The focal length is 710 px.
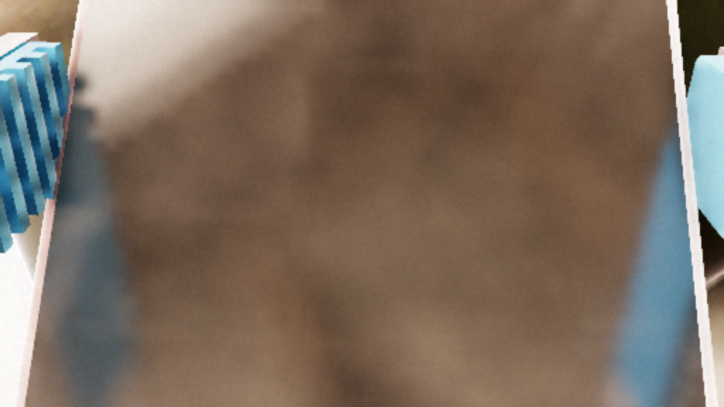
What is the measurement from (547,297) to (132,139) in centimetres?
5.2

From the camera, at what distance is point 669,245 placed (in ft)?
0.27

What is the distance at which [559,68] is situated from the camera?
8.7 cm

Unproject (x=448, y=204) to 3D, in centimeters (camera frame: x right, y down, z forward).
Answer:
(1.0, 0.0, 8.3)

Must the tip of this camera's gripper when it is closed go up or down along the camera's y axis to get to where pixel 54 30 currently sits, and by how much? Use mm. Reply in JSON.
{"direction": "up", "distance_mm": 19}

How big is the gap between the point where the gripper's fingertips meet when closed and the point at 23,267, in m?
0.08

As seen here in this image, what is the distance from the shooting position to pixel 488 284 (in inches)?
3.14

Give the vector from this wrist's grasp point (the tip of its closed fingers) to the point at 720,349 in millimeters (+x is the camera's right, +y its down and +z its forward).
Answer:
(65, 39, 42)

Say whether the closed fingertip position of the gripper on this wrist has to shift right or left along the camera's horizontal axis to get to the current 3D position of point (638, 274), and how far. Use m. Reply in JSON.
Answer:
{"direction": "right", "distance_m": 0.030}

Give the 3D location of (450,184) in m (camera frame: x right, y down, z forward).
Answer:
(0.010, -0.002, 0.083)

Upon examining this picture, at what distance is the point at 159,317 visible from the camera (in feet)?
0.26

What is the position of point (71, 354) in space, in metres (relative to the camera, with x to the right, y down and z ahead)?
(-0.032, 0.017, 0.079)

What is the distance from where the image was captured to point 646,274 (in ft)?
0.26

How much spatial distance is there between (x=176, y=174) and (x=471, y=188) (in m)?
0.04

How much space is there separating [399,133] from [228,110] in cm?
2.1

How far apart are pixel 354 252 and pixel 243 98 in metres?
0.02

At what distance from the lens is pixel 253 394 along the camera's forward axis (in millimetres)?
77

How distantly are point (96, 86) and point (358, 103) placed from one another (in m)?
0.03

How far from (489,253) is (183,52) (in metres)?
0.04

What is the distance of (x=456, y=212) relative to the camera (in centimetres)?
8.2

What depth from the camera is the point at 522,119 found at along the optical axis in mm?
85

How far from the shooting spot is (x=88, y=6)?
9.1 centimetres
